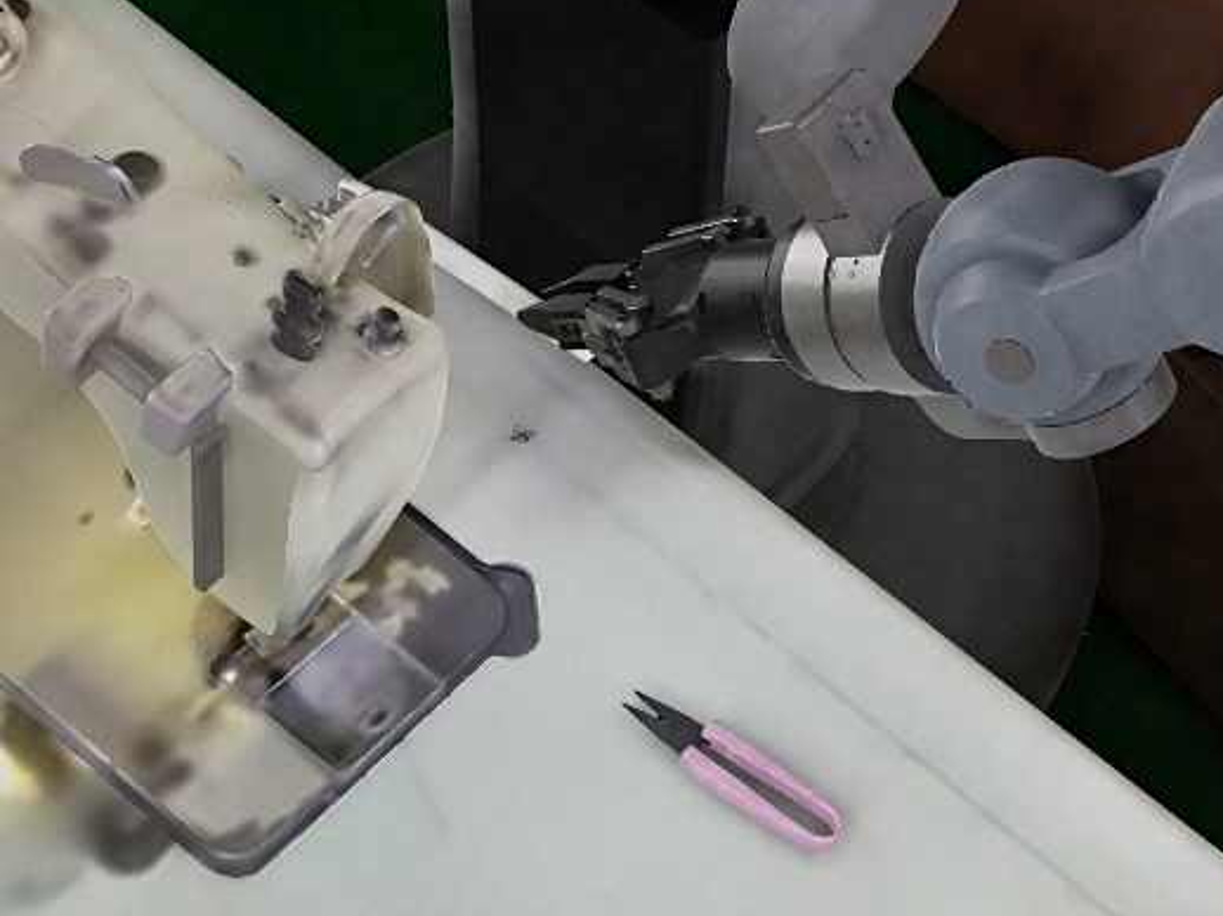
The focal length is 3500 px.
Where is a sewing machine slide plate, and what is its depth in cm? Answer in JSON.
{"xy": [364, 666], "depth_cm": 146.6}
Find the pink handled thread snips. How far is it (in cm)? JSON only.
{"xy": [737, 794], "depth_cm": 145.0}
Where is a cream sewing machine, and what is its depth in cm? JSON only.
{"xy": [218, 385], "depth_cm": 127.4}
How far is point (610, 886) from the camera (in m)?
1.424
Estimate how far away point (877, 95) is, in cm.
131.7
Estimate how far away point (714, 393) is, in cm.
188.1
